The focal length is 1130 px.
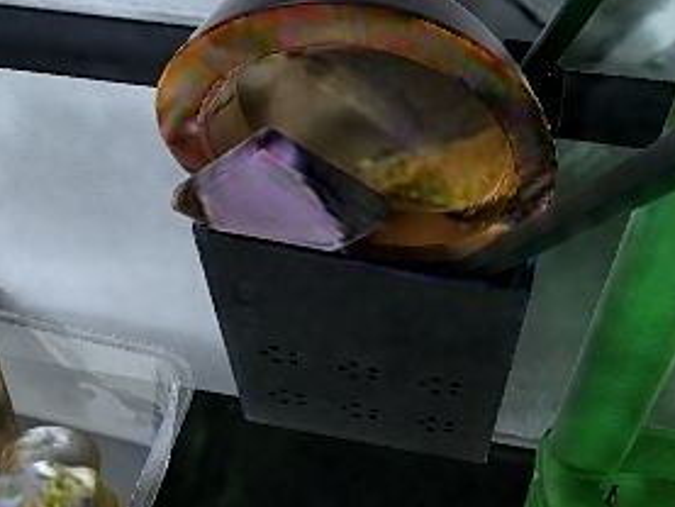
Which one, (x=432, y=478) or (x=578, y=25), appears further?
(x=432, y=478)

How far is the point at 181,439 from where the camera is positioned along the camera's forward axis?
47.8 centimetres

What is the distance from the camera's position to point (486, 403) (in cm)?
30.4

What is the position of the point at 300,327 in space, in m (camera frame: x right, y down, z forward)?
(-0.010, 0.019, 0.289)

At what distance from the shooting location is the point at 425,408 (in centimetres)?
31.7

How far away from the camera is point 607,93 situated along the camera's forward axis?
0.29 meters

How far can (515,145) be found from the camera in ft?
0.74

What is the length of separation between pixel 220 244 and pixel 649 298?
11.4 cm

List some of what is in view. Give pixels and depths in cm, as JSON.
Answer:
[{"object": "black utensil holder", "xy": [296, 366], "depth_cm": 31.2}]

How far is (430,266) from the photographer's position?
336 mm

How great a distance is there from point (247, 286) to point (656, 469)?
18.4 cm

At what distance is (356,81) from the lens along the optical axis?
0.808 feet

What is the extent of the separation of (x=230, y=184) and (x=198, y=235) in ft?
0.10

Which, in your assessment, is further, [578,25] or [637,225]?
[637,225]

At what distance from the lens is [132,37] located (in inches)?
11.99

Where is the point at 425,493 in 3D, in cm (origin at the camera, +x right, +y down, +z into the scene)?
(3.6, 9.8, 46.5)

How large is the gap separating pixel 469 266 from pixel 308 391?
0.09 m
